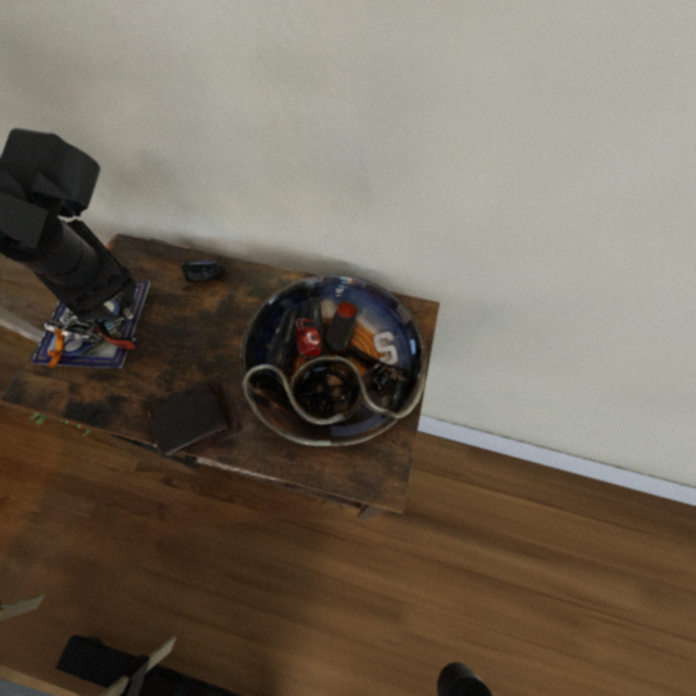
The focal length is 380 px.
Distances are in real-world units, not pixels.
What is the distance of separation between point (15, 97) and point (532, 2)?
2.077 feet

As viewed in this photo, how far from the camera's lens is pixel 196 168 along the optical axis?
1.748 feet

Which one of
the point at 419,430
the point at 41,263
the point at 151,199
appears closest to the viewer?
the point at 41,263

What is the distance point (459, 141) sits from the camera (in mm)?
402

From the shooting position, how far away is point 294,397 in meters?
0.535

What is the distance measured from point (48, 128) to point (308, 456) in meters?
0.603

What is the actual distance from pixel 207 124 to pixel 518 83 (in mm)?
354

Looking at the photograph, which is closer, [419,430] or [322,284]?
[322,284]

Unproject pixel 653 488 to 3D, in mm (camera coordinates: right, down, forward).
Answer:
(955, 441, 1175)

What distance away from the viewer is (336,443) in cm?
50.6

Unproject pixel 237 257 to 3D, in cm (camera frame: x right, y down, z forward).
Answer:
(-20.6, -16.9, 70.0)

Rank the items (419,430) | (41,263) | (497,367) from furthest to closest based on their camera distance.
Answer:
(419,430) → (497,367) → (41,263)

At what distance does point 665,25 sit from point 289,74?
1.048 feet

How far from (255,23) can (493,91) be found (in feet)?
0.767

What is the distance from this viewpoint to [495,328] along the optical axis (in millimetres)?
686

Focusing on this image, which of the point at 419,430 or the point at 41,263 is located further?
the point at 419,430

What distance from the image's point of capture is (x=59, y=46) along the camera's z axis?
426 millimetres

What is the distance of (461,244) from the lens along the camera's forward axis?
528 mm

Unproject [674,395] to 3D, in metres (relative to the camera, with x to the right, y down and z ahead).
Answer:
(0.628, 0.091, 0.721)

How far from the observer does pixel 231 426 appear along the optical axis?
559mm

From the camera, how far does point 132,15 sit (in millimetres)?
377

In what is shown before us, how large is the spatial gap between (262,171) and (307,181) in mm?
63
